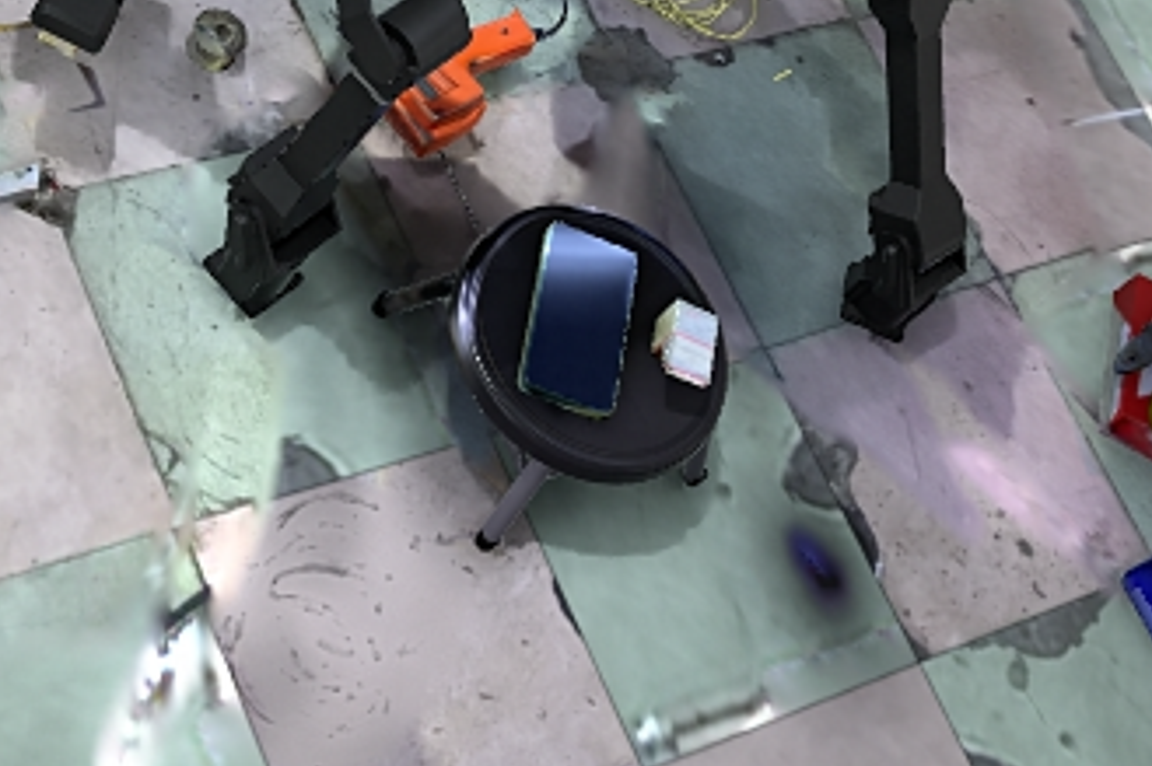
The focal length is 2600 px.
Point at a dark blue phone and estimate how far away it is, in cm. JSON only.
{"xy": [583, 327], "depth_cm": 212.0}
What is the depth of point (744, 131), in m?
2.490
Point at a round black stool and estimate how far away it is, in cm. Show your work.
Location: (632, 452)
Endpoints: (504, 220), (621, 485)
Size in the image = sqrt((621 - 504)^2 + (485 - 220)^2) = 290 px
Real size ≈ 23.9 cm
Depth = focal length * real size / size in the image = 2600 * 23.9 / 290 = 214.3 cm
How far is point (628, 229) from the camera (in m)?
2.213
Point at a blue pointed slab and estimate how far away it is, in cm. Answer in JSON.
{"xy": [1143, 585], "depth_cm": 237.3}
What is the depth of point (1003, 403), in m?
2.443
